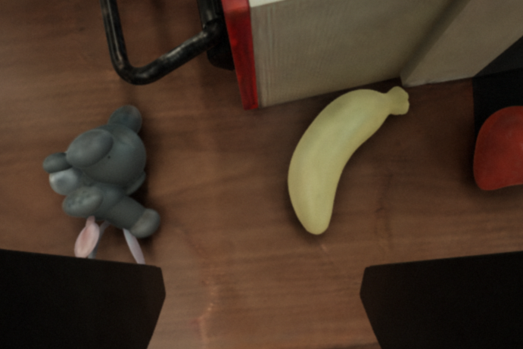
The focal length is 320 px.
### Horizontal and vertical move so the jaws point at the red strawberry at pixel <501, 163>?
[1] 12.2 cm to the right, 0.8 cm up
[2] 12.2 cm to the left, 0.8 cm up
1

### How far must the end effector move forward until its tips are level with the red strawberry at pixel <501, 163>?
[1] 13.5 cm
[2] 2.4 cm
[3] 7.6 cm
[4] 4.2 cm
3

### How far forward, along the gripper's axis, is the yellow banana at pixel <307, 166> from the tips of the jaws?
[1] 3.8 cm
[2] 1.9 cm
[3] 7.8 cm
3

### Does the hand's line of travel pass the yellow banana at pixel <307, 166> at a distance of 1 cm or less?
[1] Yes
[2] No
2

